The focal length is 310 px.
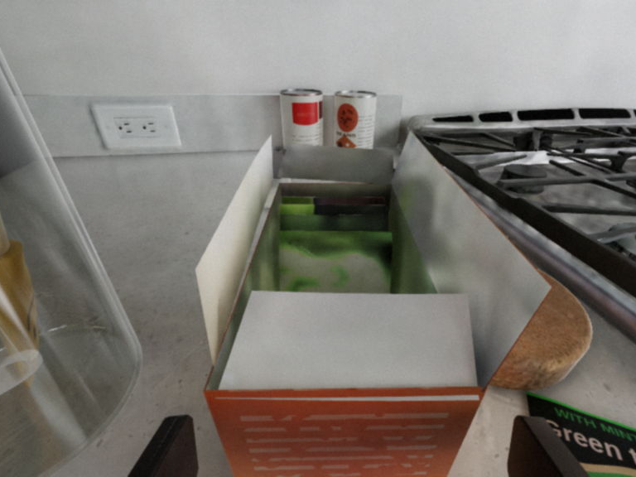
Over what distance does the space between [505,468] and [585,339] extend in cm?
9.4

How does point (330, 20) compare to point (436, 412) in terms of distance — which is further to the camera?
point (330, 20)

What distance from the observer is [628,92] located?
68.1 centimetres

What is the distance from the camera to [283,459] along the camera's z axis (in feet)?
0.315

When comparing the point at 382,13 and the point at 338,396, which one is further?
the point at 382,13

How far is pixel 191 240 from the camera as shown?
1.125 ft

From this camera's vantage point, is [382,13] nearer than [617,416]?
No

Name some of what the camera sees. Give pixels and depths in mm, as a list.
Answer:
- white label can (358, 113): 519 mm

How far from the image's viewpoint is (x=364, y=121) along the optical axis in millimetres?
529

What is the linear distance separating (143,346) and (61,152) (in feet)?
1.797

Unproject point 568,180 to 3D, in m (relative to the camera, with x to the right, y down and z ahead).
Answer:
(0.317, -0.074, 0.368)

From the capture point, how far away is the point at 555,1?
1.867 feet

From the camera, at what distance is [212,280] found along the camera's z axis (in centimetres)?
7.6

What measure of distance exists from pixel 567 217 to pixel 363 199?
1.385 feet

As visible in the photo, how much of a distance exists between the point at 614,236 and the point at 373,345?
30.3 centimetres

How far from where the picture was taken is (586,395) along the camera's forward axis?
179 mm

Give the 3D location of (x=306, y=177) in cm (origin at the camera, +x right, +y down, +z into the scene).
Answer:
(-0.6, -3.8, 19.2)

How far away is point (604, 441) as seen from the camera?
0.153 m
